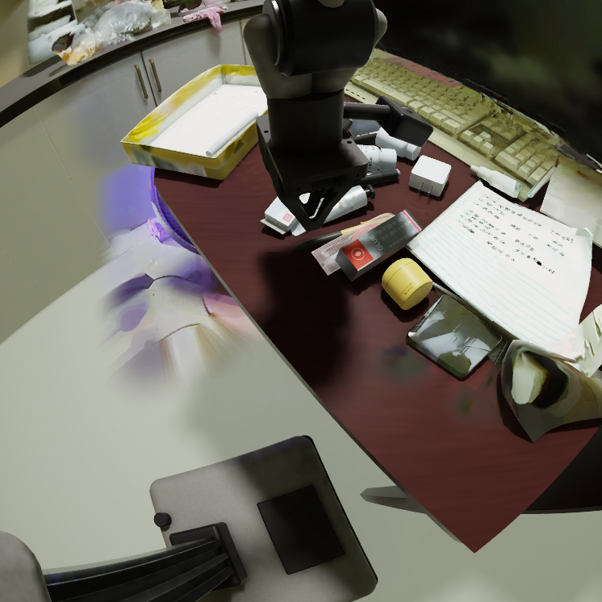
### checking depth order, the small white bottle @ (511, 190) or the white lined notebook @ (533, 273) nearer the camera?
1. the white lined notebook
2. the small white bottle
1

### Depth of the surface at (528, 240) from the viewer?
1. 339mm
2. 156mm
1

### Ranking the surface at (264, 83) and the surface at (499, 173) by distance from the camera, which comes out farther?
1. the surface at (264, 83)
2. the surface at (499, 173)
2

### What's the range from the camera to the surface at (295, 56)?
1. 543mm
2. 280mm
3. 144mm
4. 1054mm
3

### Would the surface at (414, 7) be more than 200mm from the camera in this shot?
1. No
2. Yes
2

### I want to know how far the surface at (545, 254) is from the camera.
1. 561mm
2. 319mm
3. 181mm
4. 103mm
2

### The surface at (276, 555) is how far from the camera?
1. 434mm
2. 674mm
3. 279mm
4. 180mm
2

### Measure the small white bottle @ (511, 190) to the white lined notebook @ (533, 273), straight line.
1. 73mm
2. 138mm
2

